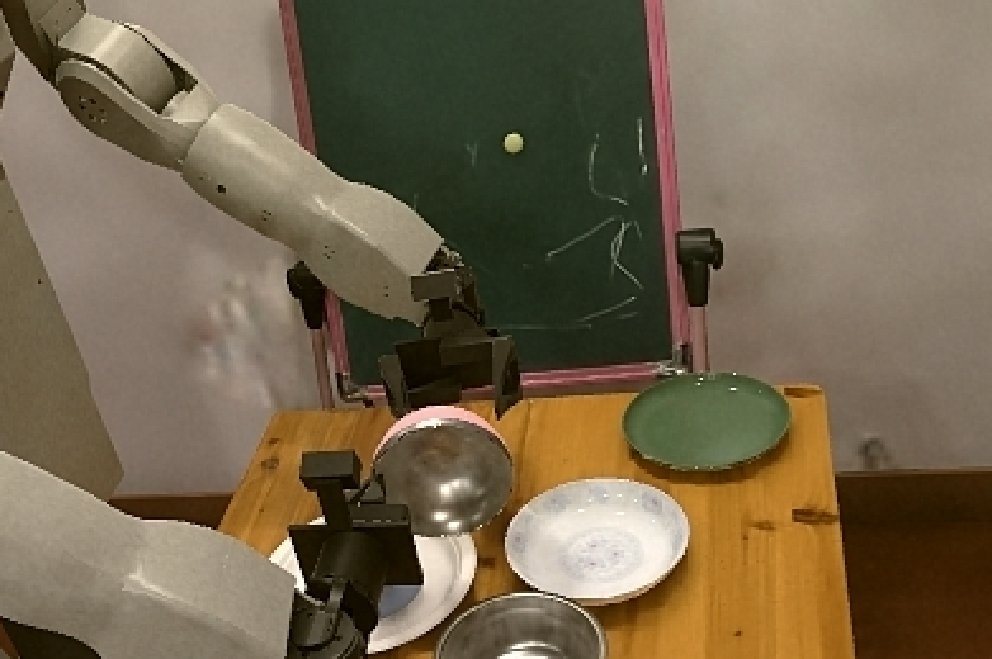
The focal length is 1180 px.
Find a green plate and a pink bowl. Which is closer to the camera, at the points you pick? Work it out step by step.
Green plate: at (704, 437), depth ≈ 130.1 cm
Pink bowl: at (440, 472), depth ≈ 107.6 cm
Comparison: 107.6 < 130.1
Closer to the camera: pink bowl
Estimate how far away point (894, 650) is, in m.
1.874
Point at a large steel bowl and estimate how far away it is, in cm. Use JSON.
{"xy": [485, 657], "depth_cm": 110.5}
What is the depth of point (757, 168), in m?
1.785
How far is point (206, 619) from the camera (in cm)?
79.2
